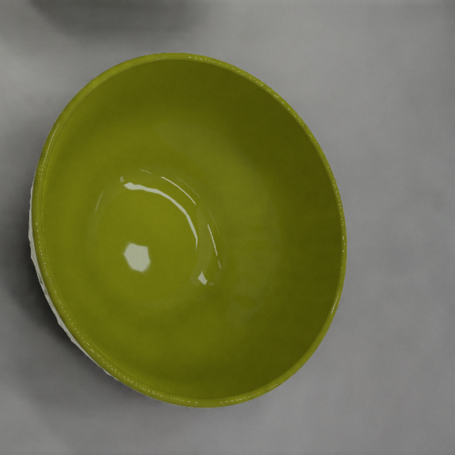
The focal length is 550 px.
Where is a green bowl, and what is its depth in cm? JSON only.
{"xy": [229, 280], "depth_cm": 21.9}
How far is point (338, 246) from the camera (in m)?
0.20
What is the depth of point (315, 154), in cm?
20.1
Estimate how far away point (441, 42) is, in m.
0.33
